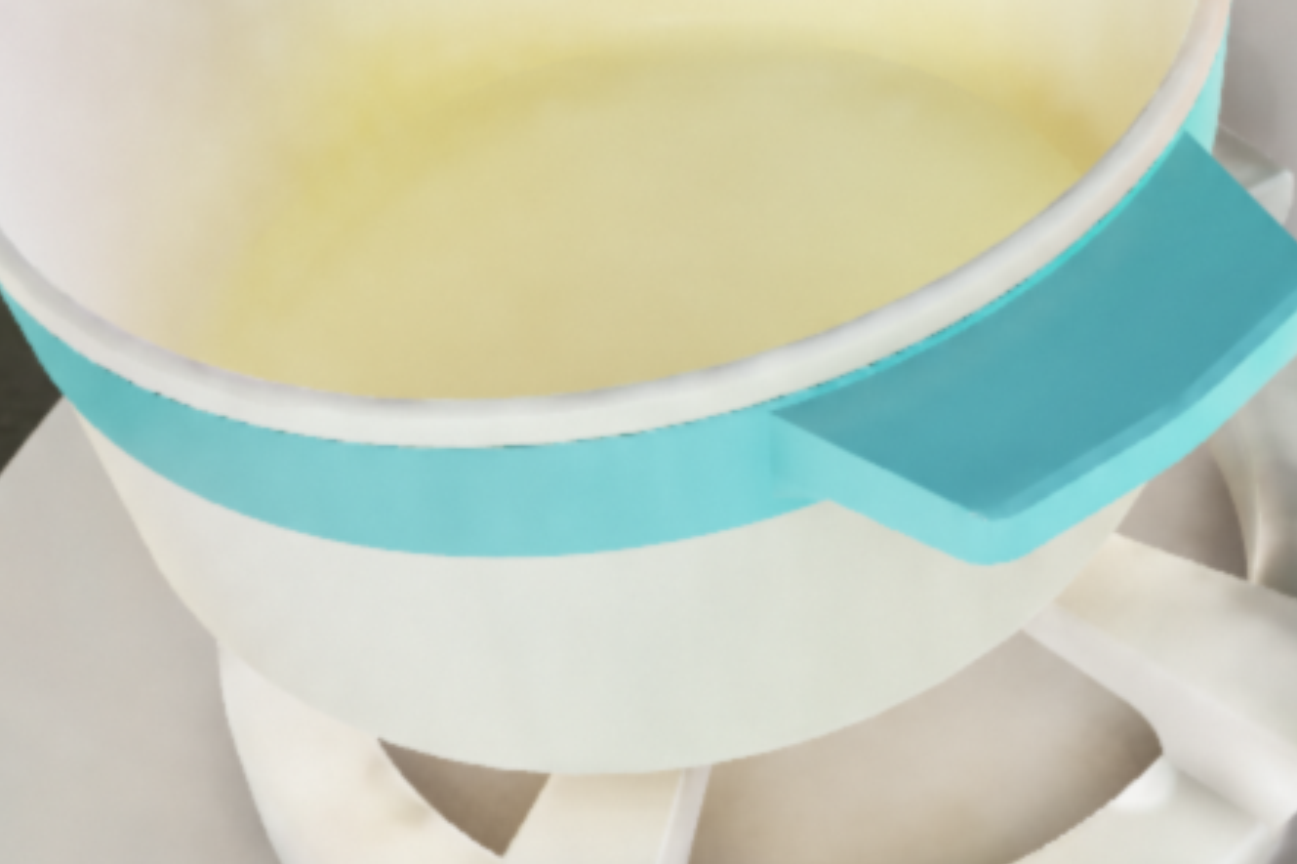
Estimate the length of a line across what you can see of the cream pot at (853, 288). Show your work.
Real span ~ 10.7 cm
Edge pixels: (20, 328), (1226, 40)
Apparent span = sqrt((1226 - 20)**2 + (328 - 40)**2) = 1240 px
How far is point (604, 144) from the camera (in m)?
0.307
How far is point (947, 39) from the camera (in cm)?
30.4
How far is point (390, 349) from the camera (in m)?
0.283
